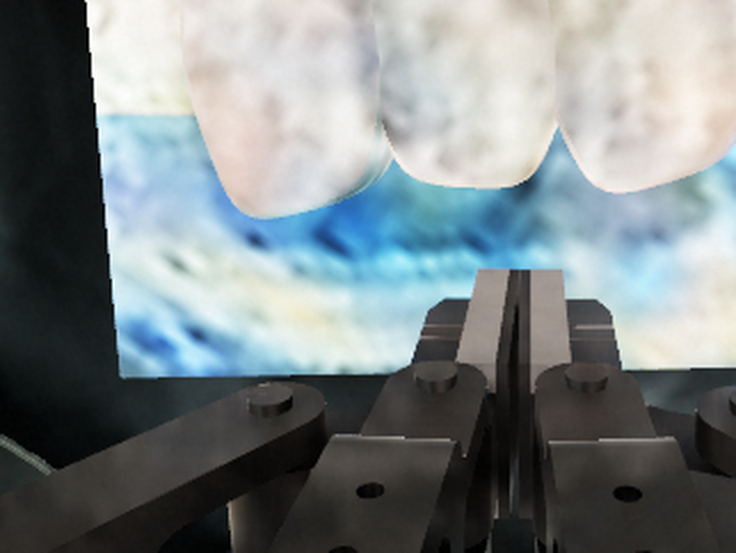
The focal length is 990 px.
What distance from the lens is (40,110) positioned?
191 millimetres

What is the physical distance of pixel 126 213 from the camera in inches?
6.82

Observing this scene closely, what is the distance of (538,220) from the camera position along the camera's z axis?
158mm

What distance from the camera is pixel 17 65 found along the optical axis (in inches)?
7.48

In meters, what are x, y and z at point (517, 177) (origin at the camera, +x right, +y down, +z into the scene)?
(0.022, -0.015, 0.145)

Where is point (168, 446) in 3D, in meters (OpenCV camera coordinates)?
(-0.020, 0.017, 0.109)

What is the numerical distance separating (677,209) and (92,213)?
109 mm

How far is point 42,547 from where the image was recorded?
0.309 ft

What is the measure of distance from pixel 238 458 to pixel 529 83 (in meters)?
0.068

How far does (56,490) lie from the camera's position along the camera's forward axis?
103 millimetres

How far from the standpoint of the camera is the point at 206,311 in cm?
17.4

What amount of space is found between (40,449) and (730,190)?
5.61 inches

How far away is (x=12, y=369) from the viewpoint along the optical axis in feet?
0.677

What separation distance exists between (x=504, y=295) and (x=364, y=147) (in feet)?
0.099

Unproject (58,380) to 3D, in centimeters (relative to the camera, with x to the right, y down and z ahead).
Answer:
(-5.9, 1.9, 20.5)

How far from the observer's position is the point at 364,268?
0.545 ft
